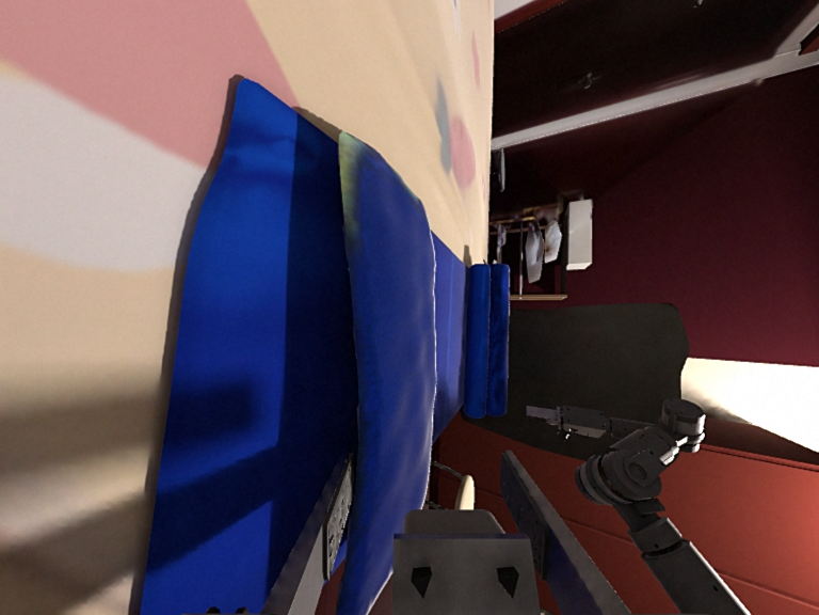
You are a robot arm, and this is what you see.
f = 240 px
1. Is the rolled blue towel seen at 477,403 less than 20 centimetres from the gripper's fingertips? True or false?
False.
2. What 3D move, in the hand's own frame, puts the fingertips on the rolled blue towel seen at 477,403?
Right: 12.5 centimetres, down: 11.4 centimetres and forward: 32.9 centimetres.
